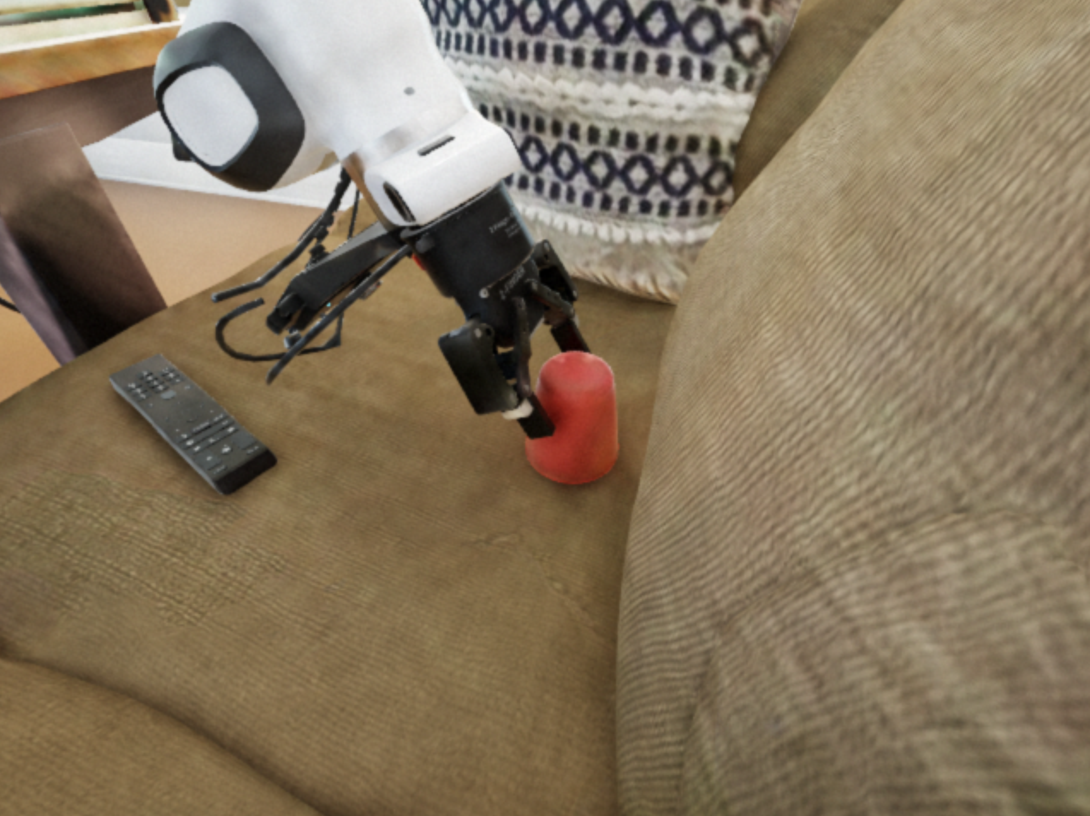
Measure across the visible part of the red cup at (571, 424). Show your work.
Actual span ≈ 10.4 cm
Opposite edges: (571, 352), (571, 484)
Span in pixels = 484 - 352 = 132 px
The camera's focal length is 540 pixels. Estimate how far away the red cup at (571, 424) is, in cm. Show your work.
Distance = focal length · actual span / span in pixels = 540 · 10.4 / 132 = 42.5 cm
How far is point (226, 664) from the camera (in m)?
0.316
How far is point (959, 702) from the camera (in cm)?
12.8
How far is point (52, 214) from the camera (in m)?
0.511
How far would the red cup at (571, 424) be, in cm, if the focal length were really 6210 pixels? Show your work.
Distance = focal length · actual span / span in pixels = 6210 · 10.4 / 132 = 489.3 cm
